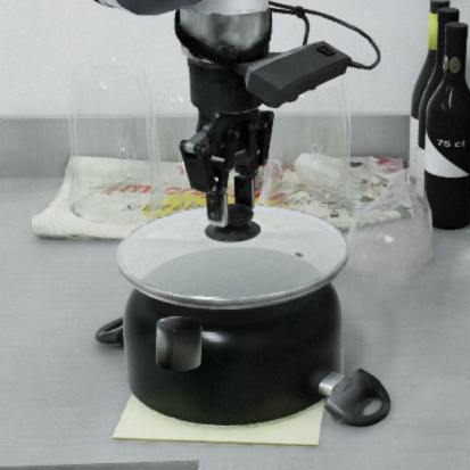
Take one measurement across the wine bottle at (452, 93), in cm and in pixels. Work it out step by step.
True span ≈ 29.5 cm
Opposite edges: (448, 229), (455, 21)
Apparent span = √((455 − 448)² + (229 − 21)²) = 208 px
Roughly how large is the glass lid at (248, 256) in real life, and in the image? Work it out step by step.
True span ≈ 24.2 cm
Opposite edges: (116, 256), (347, 256)
Apparent span = 347 − 116 = 231 px
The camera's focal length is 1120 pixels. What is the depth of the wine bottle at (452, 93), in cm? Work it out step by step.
Distance from the camera = focal length × true span / apparent span = 1120 × 29.5 / 208 = 158.8 cm
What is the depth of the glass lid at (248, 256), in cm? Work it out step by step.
Distance from the camera = focal length × true span / apparent span = 1120 × 24.2 / 231 = 117.3 cm
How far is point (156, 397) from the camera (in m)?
1.173
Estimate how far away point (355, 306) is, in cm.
141.3
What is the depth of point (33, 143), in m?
1.756
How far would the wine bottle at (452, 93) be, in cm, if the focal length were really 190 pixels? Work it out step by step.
Distance from the camera = focal length × true span / apparent span = 190 × 29.5 / 208 = 26.9 cm
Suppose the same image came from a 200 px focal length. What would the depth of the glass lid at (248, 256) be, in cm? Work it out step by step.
Distance from the camera = focal length × true span / apparent span = 200 × 24.2 / 231 = 21.0 cm
